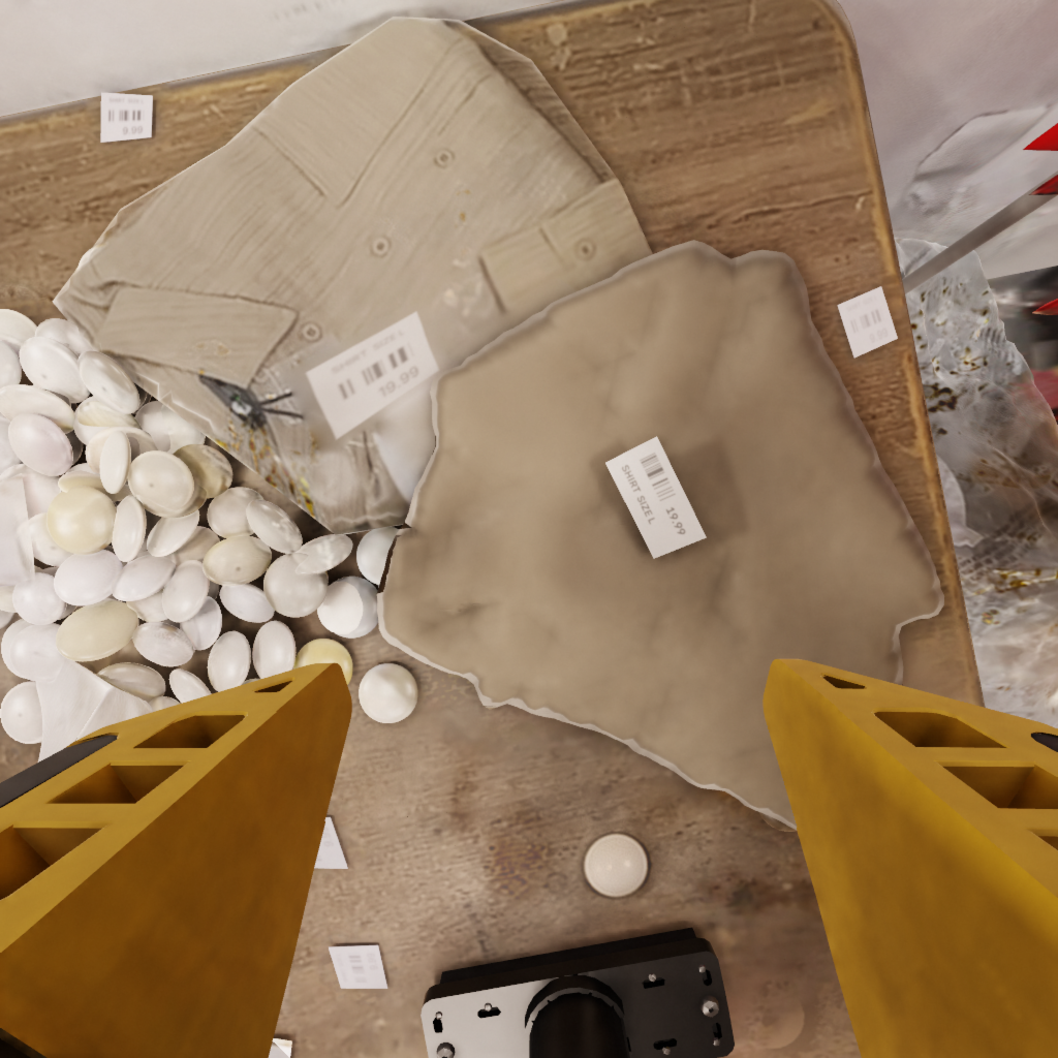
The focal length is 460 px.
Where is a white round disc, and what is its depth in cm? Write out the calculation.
Position in the image: (296, 601)
Edges: (271, 564), (318, 607)
Apparent span = √((318 - 271)² + (607 - 564)²) = 64 px
Physical span ≈ 4.2 cm
Distance from the camera = focal length · physical span / apparent span = 460 · 4.2 / 64 = 30.2 cm
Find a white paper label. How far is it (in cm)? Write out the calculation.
Position in the image: (128, 118)
Edges: (101, 117), (151, 117)
Apparent span = 151 - 101 = 50 px
Physical span ≈ 3.8 cm
Distance from the camera = focal length · physical span / apparent span = 460 · 3.8 / 50 = 35.0 cm
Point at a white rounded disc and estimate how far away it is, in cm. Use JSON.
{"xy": [370, 607], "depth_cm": 32.2}
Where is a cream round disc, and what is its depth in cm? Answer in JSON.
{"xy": [104, 633], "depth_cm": 29.9}
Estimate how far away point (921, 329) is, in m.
0.75
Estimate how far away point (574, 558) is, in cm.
30.6
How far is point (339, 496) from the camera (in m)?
0.31
